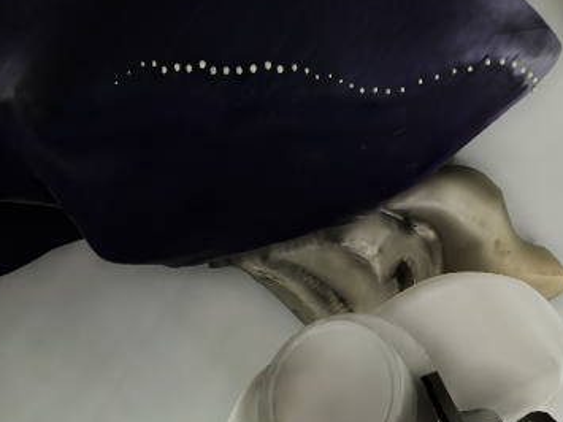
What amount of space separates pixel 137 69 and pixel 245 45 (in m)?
0.065

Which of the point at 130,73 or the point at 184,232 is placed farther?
the point at 184,232

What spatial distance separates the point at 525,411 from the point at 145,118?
1.013ft

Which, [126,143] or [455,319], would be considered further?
[126,143]

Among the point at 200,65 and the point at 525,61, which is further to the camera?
the point at 525,61

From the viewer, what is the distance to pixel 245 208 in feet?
2.288

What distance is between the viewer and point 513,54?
692 mm

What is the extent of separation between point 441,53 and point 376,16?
0.046m

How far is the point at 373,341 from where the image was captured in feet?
1.285

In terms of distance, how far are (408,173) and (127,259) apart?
0.616ft

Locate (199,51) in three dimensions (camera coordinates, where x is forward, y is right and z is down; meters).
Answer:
(0.642, -0.048, -0.093)

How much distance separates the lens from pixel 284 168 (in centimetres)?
68.8

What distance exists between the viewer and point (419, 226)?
0.717m

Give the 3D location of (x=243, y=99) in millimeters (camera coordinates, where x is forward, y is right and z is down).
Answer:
(655, -23, -66)

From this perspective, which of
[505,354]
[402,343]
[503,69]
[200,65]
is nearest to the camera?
[402,343]

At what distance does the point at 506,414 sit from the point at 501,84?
31.5 cm

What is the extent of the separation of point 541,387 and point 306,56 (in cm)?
27.8

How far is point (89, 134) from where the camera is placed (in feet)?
2.167

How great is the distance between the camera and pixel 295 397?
393 mm

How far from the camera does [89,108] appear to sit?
65.5 centimetres

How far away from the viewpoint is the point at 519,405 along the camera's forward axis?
0.439 meters

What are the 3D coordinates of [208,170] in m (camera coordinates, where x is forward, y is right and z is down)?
(0.676, -0.045, -0.025)

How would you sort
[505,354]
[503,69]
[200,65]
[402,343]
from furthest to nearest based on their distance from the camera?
[503,69] > [200,65] > [505,354] > [402,343]
